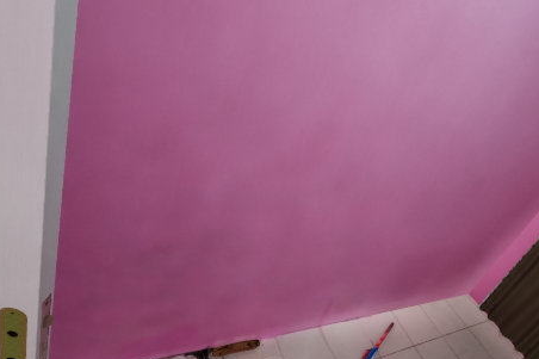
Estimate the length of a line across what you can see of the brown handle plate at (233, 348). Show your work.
Actual span ≈ 25.1 cm
Opposite edges: (212, 352), (259, 342)
Apparent span = √((259 - 212)² + (352 - 342)²) = 48 px
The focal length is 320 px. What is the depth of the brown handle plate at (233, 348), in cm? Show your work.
Distance = focal length · actual span / apparent span = 320 · 25.1 / 48 = 167.3 cm
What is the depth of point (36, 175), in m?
0.435
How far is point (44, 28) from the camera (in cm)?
35.5
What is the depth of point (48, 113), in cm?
39.8
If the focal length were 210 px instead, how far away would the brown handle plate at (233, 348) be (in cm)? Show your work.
Distance = focal length · actual span / apparent span = 210 · 25.1 / 48 = 109.8 cm
